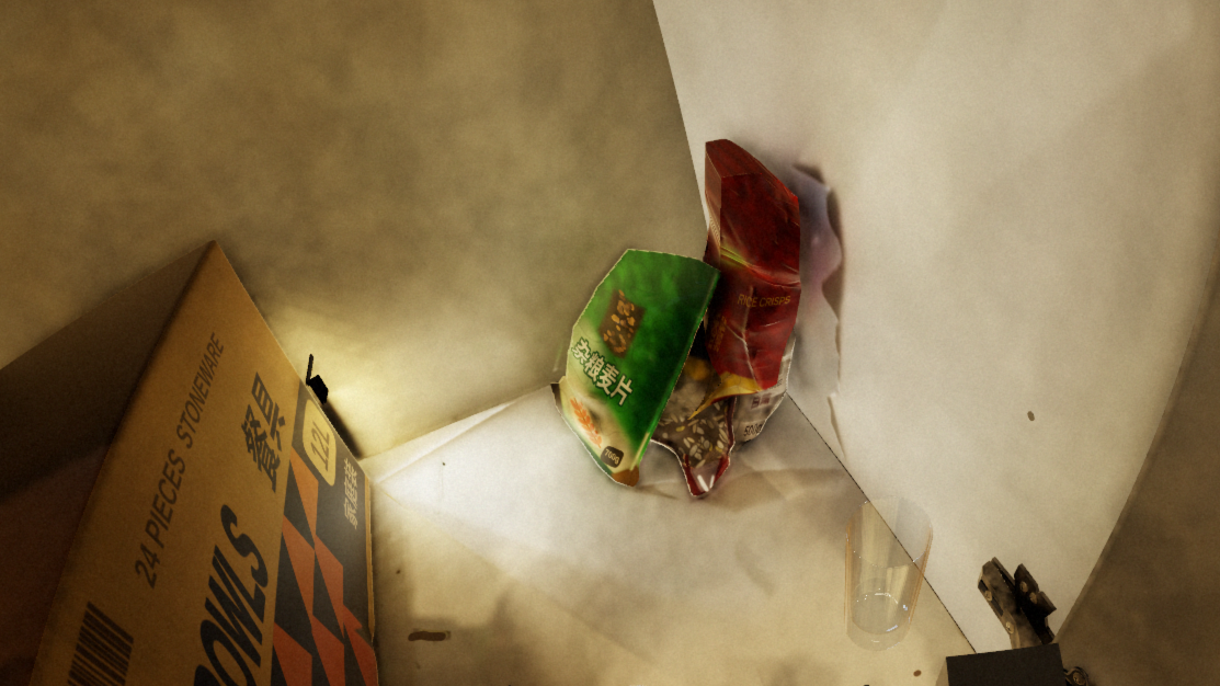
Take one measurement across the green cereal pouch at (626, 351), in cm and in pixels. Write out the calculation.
Real span ≈ 21.9 cm
Edge pixels: (587, 450), (666, 253)
Span in pixels = √((666 - 587)² + (450 - 253)²) = 212 px
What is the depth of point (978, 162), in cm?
26.3
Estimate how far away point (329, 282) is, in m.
0.675
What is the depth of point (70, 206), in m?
0.540
